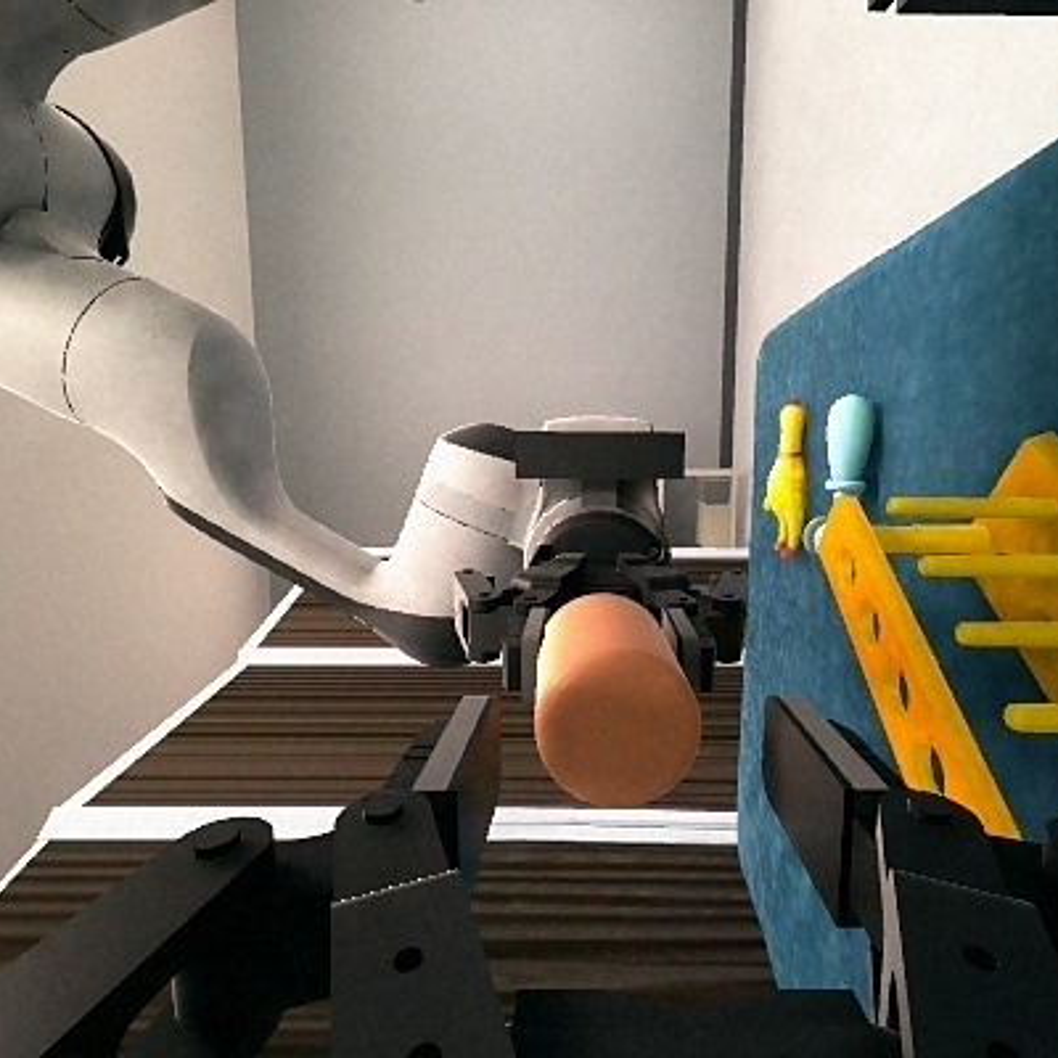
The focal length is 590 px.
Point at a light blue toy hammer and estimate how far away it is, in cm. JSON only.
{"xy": [858, 424], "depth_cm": 41.9}
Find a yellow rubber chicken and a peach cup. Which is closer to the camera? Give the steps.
Yellow rubber chicken: at (792, 509), depth ~ 56.2 cm
Peach cup: at (633, 718), depth ~ 12.8 cm
Depths: 12.8 < 56.2
Closer to the camera: peach cup
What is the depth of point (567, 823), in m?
0.88
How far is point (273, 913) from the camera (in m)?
0.07
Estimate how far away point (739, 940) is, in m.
0.73
